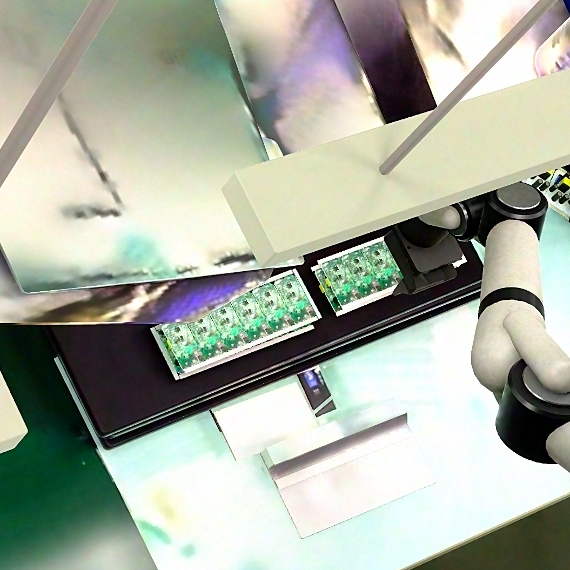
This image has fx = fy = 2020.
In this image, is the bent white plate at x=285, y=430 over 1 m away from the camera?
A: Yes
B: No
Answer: A
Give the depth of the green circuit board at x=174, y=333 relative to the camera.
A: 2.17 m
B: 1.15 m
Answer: A
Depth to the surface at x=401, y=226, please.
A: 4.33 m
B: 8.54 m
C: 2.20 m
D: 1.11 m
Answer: C
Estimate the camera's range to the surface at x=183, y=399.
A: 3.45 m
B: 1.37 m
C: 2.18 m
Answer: C
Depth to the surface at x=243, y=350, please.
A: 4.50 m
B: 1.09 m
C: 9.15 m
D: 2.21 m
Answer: D
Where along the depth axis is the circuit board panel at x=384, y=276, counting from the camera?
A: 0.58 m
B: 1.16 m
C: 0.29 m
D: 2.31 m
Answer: D
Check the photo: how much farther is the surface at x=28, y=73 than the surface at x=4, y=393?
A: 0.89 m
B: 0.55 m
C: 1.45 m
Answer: B
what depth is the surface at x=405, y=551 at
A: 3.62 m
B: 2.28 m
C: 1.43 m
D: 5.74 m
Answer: B
